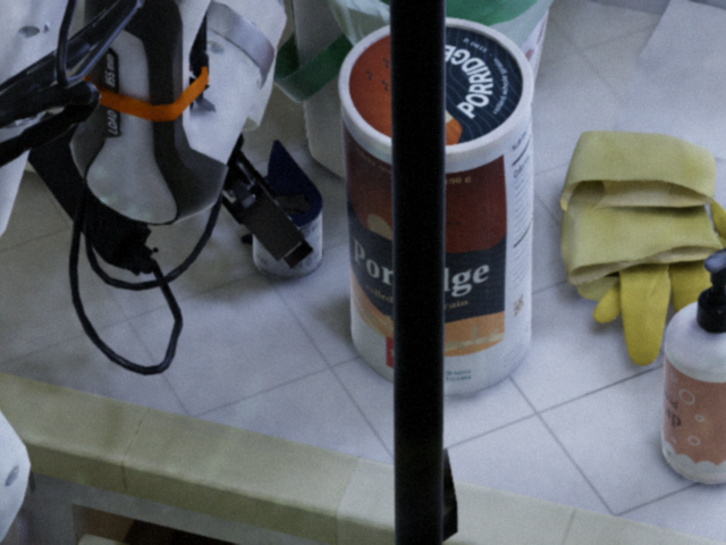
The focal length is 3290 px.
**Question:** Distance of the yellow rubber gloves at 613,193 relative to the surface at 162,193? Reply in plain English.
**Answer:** It comes to 0.46 m.

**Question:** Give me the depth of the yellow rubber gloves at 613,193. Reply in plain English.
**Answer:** Maybe 2.40 m.

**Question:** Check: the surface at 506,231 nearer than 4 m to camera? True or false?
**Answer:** true

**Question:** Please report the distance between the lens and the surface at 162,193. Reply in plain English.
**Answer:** Maybe 2.06 m.

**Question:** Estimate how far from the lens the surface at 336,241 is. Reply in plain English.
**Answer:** About 2.42 m.

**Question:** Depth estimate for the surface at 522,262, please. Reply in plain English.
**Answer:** Around 2.25 m.

